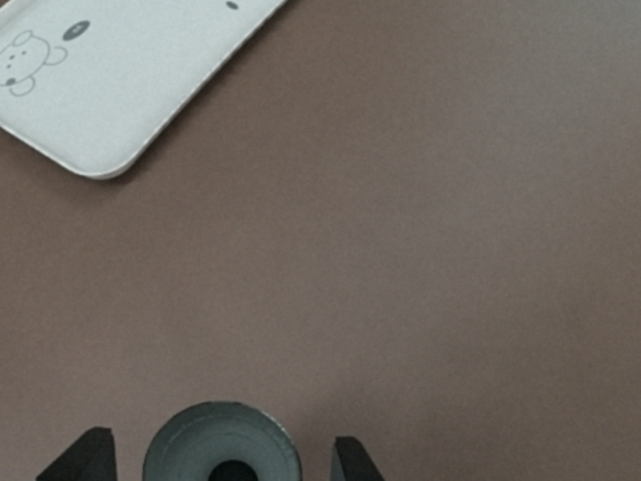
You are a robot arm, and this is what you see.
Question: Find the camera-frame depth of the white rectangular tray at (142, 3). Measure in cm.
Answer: Approximately 39.3 cm.

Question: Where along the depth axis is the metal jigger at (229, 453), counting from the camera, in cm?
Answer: Approximately 18.5 cm.

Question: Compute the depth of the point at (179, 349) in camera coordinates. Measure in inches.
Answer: Approximately 10.8 in.

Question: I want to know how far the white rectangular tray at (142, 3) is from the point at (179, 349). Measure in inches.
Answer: Approximately 11.6 in.

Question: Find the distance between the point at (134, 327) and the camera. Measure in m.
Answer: Approximately 0.276 m.

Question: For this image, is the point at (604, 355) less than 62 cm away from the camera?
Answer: Yep.

